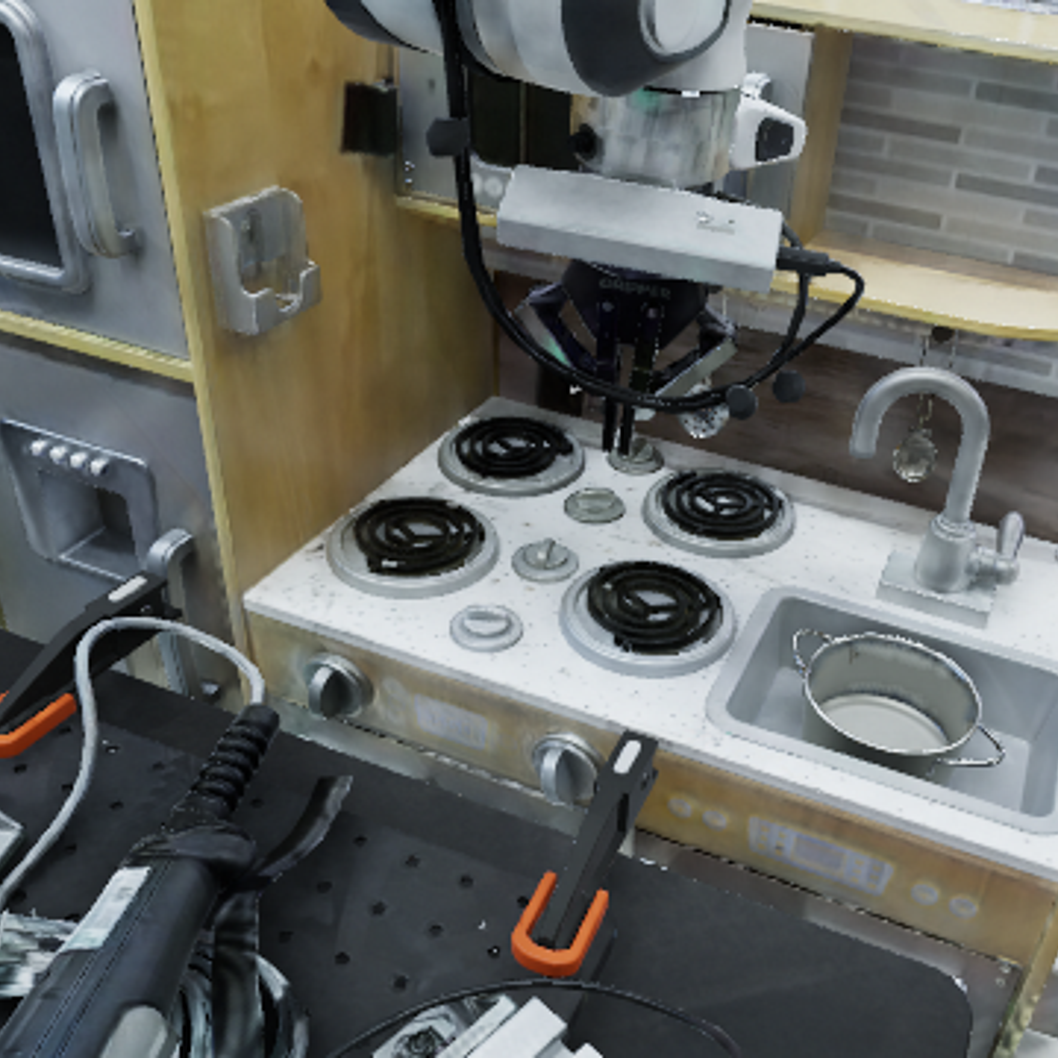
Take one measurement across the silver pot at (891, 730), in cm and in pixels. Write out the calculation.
True span ≈ 14.6 cm
Edges: (799, 672), (995, 735)
Apparent span = √((995 - 799)² + (735 - 672)²) = 206 px
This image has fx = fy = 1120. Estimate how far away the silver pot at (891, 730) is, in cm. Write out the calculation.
Depth = focal length · true span / apparent span = 1120 · 14.6 / 206 = 79.4 cm
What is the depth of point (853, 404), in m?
1.004
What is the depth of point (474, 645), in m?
0.801
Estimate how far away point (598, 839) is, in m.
0.442
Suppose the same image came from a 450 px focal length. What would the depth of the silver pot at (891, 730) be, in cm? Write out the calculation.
Depth = focal length · true span / apparent span = 450 · 14.6 / 206 = 31.9 cm
